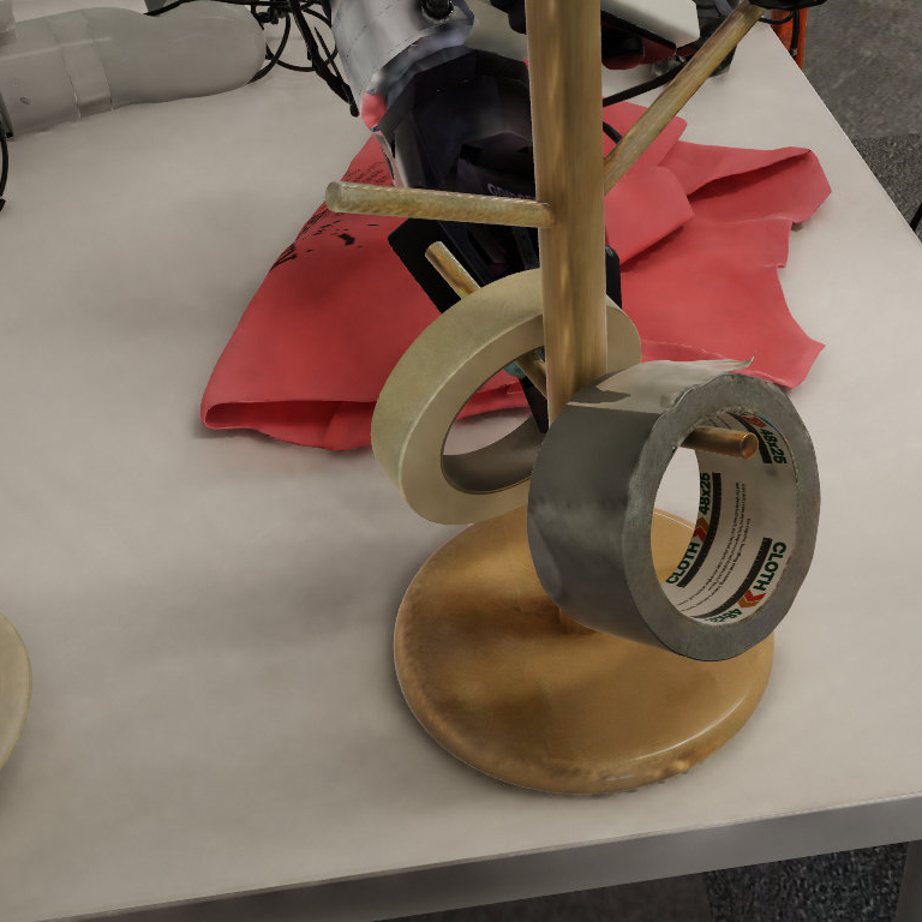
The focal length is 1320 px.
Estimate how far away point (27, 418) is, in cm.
72.6
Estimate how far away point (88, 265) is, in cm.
84.5
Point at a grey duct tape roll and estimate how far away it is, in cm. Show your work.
Position in the image: (593, 516)
Edge pixels: (662, 360), (684, 656)
Span in pixels = √((684 − 662)² + (656 − 360)²) = 297 px
True span ≈ 10.4 cm
Distance = focal length × true span / span in pixels = 1320 × 10.4 / 297 = 46.2 cm
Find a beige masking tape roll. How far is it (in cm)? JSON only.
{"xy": [403, 444], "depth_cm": 49.5}
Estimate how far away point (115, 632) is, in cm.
60.1
